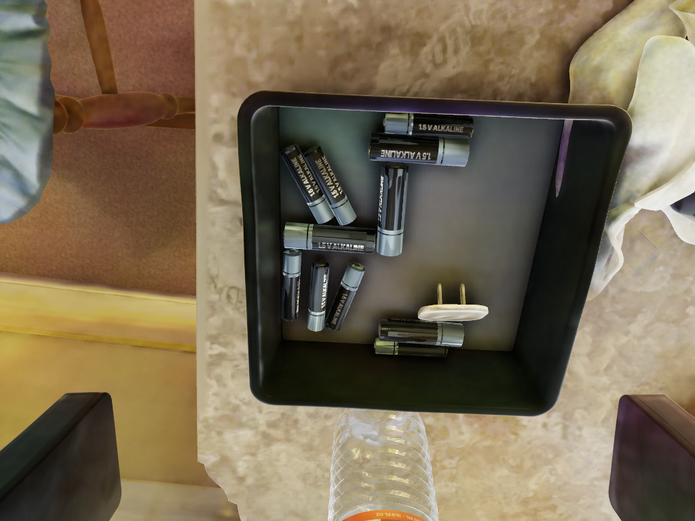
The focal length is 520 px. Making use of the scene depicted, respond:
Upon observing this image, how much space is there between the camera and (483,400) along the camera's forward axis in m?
0.29

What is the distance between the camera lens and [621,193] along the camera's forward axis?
0.803ft

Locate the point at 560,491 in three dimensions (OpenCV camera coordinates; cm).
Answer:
(16.0, 17.3, 38.7)

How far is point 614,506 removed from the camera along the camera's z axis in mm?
88

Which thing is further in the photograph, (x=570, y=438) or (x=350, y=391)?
(x=570, y=438)

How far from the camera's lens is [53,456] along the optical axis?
0.227 feet

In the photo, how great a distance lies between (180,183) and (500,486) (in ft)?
2.34

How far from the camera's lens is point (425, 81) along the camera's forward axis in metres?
0.26

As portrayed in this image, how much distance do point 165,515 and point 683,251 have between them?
55.0 centimetres

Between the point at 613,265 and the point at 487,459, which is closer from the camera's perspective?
the point at 613,265

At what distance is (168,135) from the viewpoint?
85.5 centimetres

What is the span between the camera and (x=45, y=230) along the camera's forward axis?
937mm

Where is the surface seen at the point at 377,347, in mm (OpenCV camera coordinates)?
(18, 53, 313)

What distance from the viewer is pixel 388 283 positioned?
12.01 inches

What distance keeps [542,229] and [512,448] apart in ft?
0.57

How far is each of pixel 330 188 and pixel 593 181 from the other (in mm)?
127

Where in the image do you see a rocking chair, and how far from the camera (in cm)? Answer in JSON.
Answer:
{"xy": [118, 115], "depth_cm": 55.5}

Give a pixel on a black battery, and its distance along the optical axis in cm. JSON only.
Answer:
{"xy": [398, 172], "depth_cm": 26.1}

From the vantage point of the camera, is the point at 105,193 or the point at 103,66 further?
the point at 105,193
